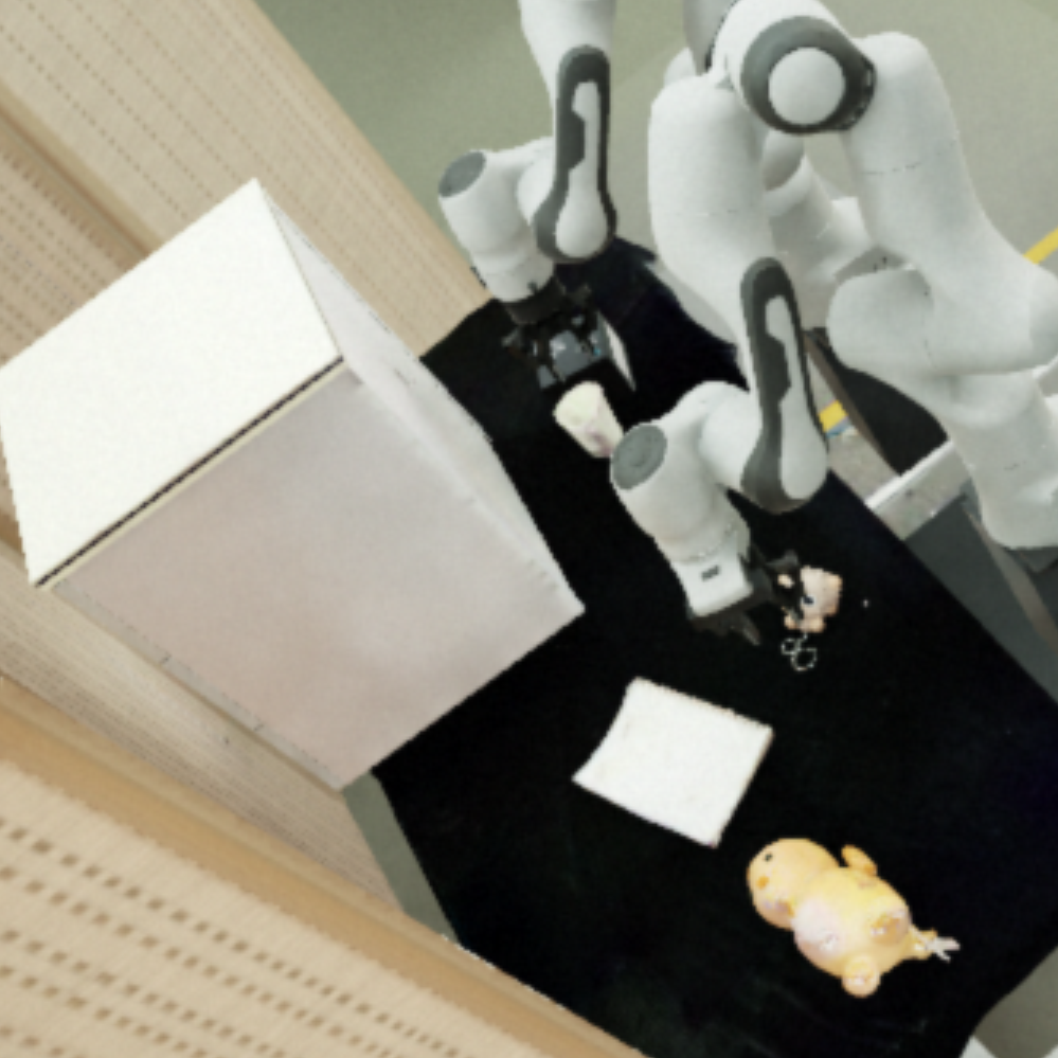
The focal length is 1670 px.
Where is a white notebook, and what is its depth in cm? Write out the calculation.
Pixel: (691, 745)
Opposite edges: (645, 816), (701, 702)
Size in pixels = √((701 − 645)² + (816 − 702)²) = 127 px
Real size ≈ 14.9 cm
Depth = focal length × real size / size in pixels = 1670 × 14.9 / 127 = 195.9 cm
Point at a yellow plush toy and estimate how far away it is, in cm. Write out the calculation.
Pixel: (834, 919)
Opposite edges: (772, 845), (895, 964)
Size in pixels = √((895 − 772)² + (964 − 845)²) = 171 px
Real size ≈ 17.8 cm
Depth = focal length × real size / size in pixels = 1670 × 17.8 / 171 = 173.8 cm
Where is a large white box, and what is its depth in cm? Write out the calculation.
Pixel: (417, 567)
Opposite edges: (99, 295), (423, 727)
Size in pixels = √((423 − 99)² + (727 − 295)²) = 540 px
Real size ≈ 64.3 cm
Depth = focal length × real size / size in pixels = 1670 × 64.3 / 540 = 198.9 cm
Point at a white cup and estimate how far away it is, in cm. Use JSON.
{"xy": [586, 401], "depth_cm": 231.1}
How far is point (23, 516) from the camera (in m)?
1.80
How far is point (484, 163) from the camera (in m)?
1.97
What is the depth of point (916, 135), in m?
1.55
